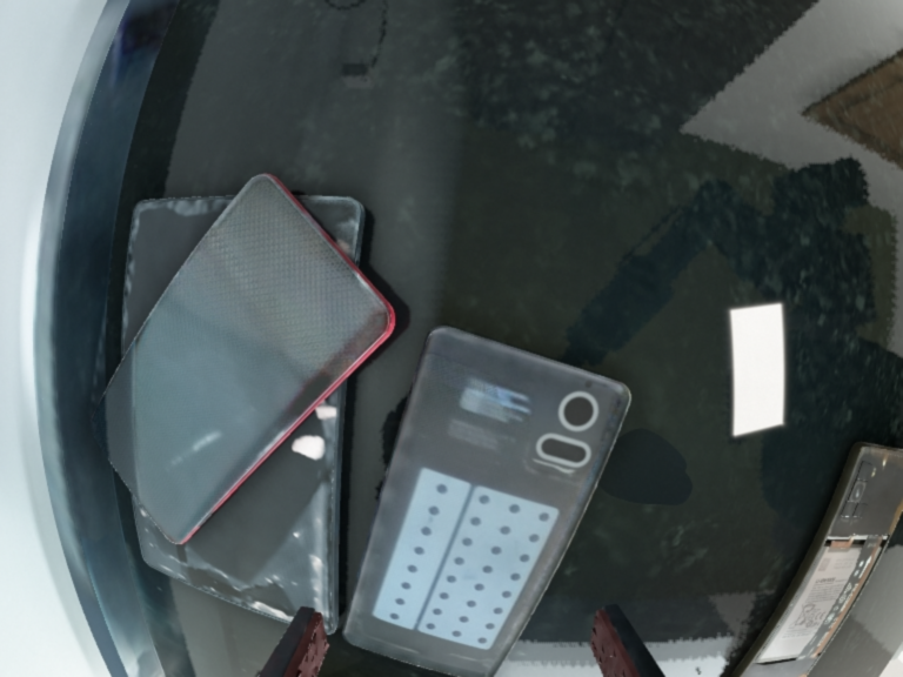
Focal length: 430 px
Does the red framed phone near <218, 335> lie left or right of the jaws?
left
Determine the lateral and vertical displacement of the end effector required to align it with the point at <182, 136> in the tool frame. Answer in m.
0.126 m to the left and 0.187 m up
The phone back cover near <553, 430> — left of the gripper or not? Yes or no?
no
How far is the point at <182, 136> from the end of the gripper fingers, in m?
0.230 m
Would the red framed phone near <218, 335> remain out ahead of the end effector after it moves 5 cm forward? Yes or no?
no
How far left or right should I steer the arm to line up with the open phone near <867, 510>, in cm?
20.8 cm to the right
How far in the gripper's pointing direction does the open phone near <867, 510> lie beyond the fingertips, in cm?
1.8 cm
